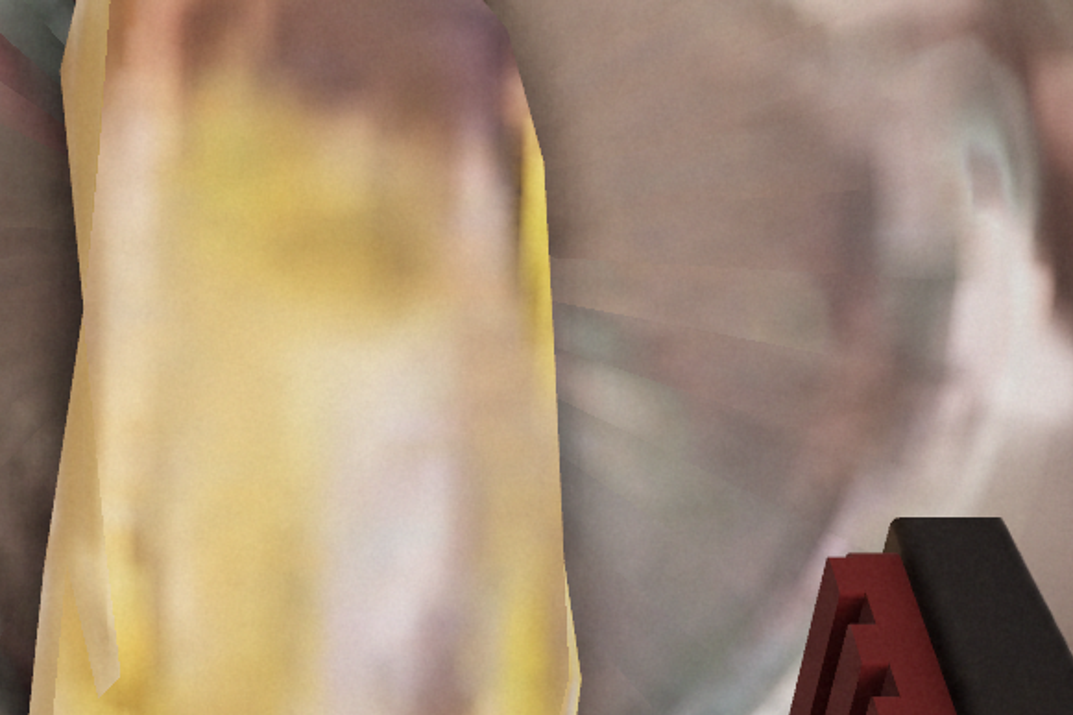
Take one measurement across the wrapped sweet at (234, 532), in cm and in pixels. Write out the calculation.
Real size ≈ 3.3 cm
Edges: (50, 532), (563, 532)
Apparent size = 563 - 50 = 513 px
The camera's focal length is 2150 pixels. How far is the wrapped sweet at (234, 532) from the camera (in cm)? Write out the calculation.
Depth = focal length · real size / apparent size = 2150 · 3.3 / 513 = 13.8 cm
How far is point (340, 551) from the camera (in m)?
0.14
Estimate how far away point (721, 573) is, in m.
0.15
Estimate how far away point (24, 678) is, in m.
0.15
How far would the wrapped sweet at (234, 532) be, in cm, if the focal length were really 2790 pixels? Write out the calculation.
Depth = focal length · real size / apparent size = 2790 · 3.3 / 513 = 17.9 cm
